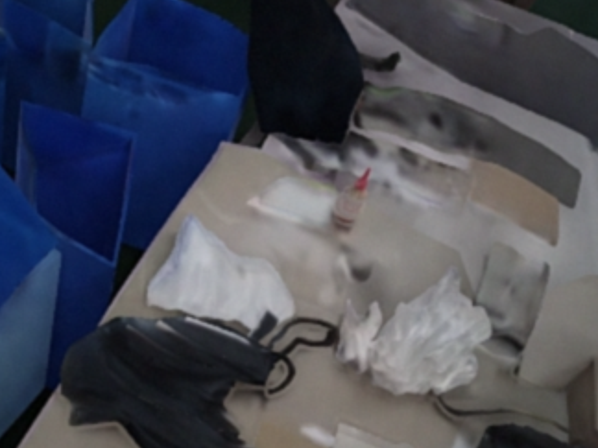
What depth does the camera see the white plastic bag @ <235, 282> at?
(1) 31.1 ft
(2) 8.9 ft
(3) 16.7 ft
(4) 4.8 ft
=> 4
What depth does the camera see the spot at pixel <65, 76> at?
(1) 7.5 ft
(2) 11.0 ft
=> 1
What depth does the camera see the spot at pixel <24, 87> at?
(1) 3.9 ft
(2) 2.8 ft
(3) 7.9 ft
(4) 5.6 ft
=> 3
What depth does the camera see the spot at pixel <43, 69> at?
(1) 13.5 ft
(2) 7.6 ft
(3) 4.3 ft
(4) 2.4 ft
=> 2
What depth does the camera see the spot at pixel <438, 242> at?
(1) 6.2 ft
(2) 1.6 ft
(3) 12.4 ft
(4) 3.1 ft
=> 1
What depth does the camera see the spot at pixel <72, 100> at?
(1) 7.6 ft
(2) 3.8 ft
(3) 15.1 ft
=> 1
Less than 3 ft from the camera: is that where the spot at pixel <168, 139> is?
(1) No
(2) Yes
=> 1
